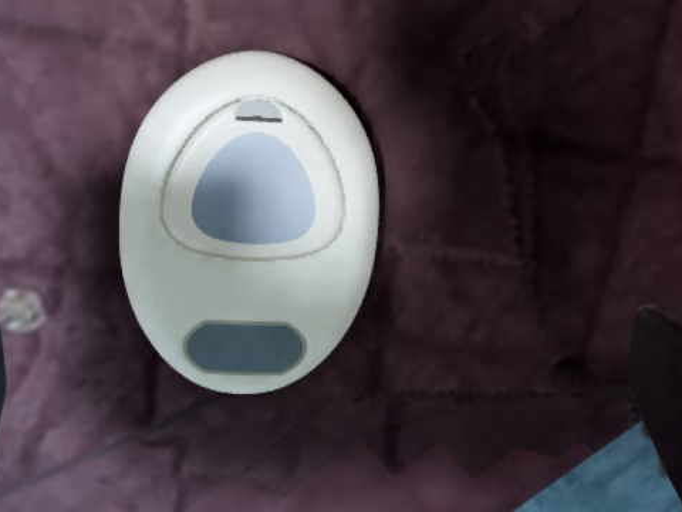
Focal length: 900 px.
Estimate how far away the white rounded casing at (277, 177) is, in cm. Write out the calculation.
True size ≈ 3.3 cm
Endpoints: (169, 177), (336, 177)
Apparent size = 336 - 169 = 167 px
Depth = focal length × true size / apparent size = 900 × 3.3 / 167 = 17.8 cm
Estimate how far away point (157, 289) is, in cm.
18.7
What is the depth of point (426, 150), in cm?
20.1
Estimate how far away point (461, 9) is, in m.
0.192
